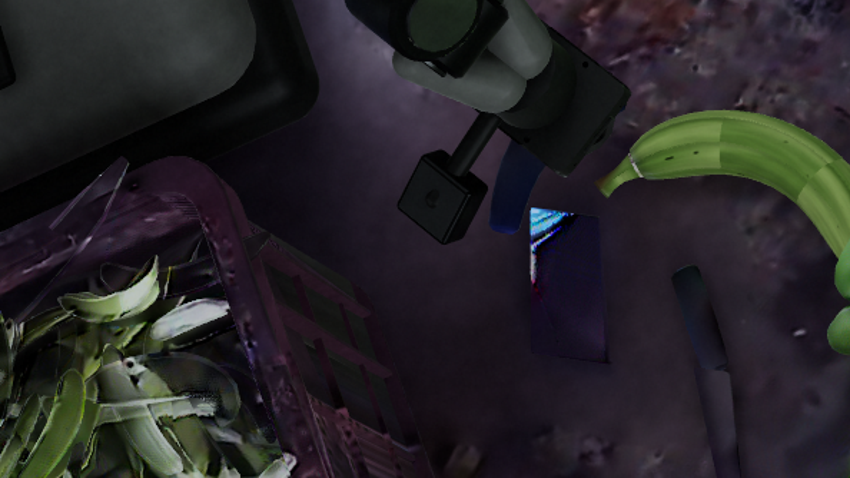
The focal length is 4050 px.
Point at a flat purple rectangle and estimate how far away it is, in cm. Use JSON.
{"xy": [563, 242], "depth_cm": 255.6}
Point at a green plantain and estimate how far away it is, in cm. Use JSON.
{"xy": [800, 178], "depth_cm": 250.3}
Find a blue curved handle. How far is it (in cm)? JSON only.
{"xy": [518, 182], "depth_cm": 251.5}
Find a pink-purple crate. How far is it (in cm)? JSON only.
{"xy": [160, 212], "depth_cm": 236.1}
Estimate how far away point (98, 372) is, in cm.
232.7
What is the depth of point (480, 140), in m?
2.42
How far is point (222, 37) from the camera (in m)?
2.46
